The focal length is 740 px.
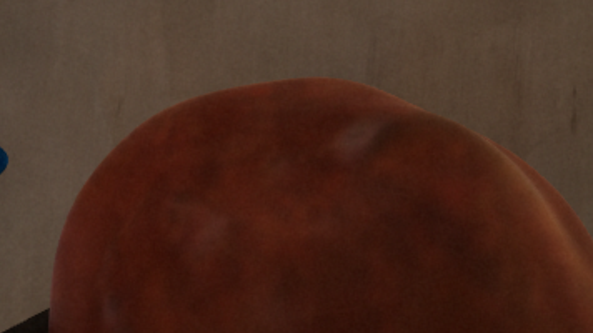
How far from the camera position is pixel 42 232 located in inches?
8.53

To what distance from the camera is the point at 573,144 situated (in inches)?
8.72

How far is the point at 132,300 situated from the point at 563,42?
18.3 cm

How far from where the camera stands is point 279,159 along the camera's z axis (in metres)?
0.077

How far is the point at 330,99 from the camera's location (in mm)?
88

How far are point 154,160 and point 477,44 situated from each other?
158 millimetres

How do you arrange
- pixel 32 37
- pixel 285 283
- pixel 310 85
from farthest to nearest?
1. pixel 32 37
2. pixel 310 85
3. pixel 285 283

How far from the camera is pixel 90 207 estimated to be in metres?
0.084

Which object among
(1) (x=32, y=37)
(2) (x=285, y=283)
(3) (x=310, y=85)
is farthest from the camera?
(1) (x=32, y=37)

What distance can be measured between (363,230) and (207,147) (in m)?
0.020

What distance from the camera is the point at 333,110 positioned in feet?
0.277

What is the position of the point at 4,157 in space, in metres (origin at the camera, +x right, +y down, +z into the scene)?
(-0.064, -0.002, 0.161)

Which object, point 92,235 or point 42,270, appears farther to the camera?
point 42,270

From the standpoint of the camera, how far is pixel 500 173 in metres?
0.078

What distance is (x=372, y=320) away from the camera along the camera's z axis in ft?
0.225

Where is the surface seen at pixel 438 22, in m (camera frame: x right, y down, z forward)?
(0.041, -0.042, 0.220)

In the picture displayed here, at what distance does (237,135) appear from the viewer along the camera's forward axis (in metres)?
0.081

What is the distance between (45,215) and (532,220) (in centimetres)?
17.1

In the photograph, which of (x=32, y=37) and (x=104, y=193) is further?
(x=32, y=37)

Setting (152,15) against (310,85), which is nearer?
(310,85)

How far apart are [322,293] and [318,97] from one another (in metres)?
0.028

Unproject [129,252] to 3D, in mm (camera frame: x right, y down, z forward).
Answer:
(-17, 9, 75)

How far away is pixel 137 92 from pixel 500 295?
164mm
